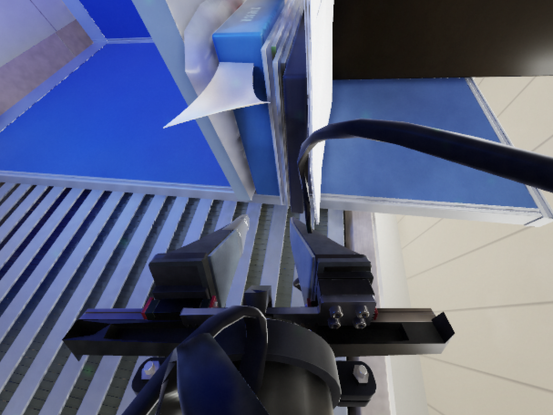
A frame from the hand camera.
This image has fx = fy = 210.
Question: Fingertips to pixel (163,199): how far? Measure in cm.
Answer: 33.0 cm

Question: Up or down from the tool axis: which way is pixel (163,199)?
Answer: Down

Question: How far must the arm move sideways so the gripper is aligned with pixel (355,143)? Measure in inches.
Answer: 6.0 in to the right

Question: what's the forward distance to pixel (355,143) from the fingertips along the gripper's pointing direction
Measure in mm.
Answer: 256 mm

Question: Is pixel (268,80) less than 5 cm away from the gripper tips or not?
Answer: No

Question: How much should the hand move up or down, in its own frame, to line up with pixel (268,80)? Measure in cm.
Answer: 10.4 cm up

